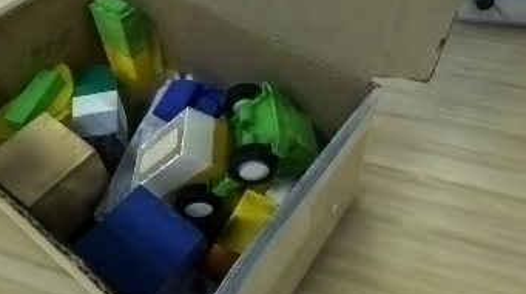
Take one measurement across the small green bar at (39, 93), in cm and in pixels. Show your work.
True size: about 5.0 cm
Opposite edges: (12, 129), (57, 72)
Apparent size = sqrt((57 - 12)^2 + (129 - 72)^2) = 73 px
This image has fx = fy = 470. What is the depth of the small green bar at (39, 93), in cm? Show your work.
Distance from the camera = focal length * true size / apparent size = 470 * 5.0 / 73 = 32.2 cm
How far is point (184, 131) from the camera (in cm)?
26.0
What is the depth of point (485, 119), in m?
0.362
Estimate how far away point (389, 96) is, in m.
0.381
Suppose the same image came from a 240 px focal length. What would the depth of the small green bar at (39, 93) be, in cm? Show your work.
Distance from the camera = focal length * true size / apparent size = 240 * 5.0 / 73 = 16.4 cm
